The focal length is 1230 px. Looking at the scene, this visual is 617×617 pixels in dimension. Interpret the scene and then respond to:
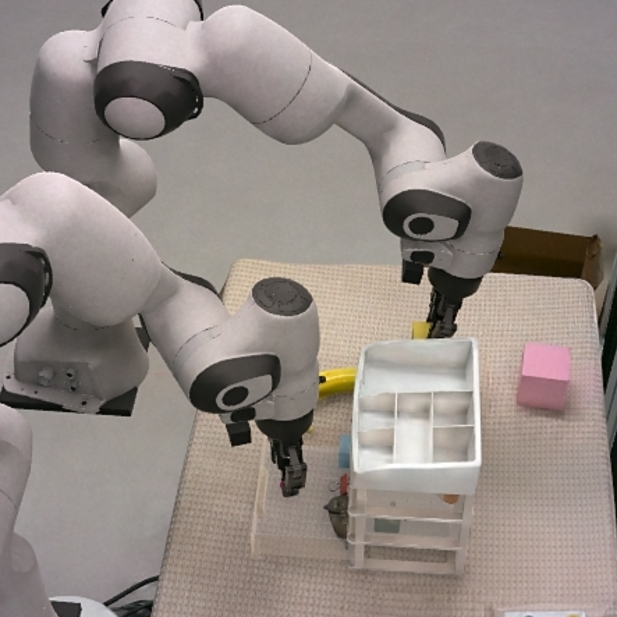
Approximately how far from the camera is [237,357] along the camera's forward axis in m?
1.383

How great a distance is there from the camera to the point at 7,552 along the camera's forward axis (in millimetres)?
1297

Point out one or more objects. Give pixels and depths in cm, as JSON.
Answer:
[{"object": "pink cube", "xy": [549, 372], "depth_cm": 181.3}]

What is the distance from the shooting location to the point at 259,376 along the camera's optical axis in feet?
4.571

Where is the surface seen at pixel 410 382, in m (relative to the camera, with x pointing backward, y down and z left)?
(-1.638, 0.098, -0.135)

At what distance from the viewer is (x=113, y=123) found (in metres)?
1.364

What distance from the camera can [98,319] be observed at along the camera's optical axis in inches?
48.21

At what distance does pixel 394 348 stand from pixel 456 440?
0.165 meters

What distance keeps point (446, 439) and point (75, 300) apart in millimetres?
560

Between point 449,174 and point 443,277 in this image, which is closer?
point 449,174

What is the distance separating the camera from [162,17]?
1.375 metres

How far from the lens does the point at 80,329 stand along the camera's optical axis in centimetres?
176.8

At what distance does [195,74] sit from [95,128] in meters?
0.173

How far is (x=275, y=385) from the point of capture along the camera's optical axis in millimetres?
1420

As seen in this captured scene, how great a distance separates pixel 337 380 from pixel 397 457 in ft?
1.051

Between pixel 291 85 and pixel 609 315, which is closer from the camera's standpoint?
pixel 291 85

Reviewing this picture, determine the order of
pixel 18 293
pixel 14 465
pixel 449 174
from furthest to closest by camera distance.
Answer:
pixel 449 174 > pixel 14 465 > pixel 18 293

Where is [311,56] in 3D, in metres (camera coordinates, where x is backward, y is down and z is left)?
(-1.414, -0.289, -0.003)
